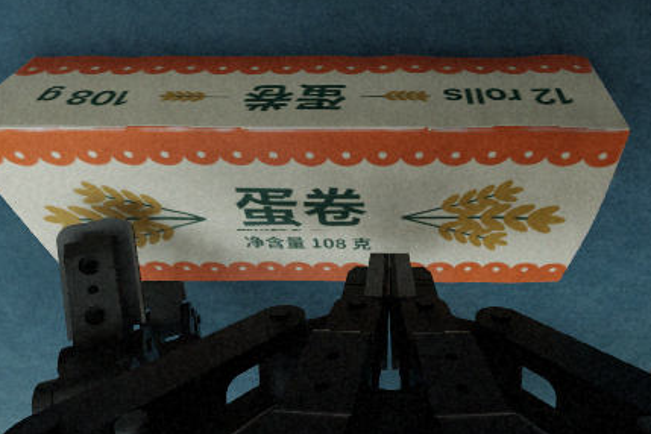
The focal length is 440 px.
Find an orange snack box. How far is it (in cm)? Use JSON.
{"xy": [465, 149], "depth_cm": 14.8}
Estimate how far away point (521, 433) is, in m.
0.061
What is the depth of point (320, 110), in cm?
14.9
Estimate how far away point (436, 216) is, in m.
0.172
